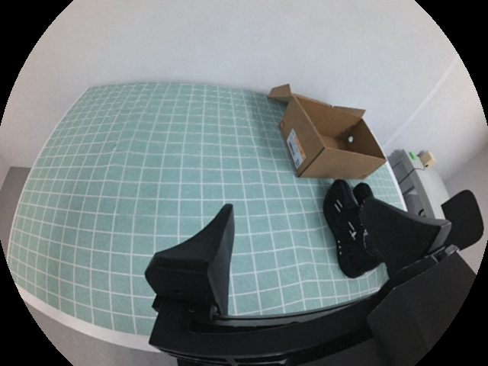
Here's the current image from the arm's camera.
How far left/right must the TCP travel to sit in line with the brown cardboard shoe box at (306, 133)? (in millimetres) Close to 108 millimetres right.
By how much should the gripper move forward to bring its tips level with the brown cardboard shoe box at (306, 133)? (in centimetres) 32.3 centimetres ahead.
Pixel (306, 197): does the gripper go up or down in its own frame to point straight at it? The gripper should go down.
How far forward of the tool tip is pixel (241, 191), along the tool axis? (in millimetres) 250 millimetres forward.
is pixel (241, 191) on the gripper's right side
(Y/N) N
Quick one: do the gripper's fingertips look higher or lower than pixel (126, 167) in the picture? In the picture, the gripper's fingertips appear lower than pixel (126, 167).
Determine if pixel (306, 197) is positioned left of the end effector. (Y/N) N
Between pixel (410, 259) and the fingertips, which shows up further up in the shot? The fingertips are further up in the shot.
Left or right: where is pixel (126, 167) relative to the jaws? Left, that's it.
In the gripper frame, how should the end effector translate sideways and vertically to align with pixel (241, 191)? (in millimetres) Move the gripper 54 millimetres left and 106 millimetres down.
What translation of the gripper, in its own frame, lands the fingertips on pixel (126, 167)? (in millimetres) Using the gripper's own axes, the move from the fingertips to pixel (126, 167) is 326 millimetres left, 37 millimetres down and 226 millimetres forward.
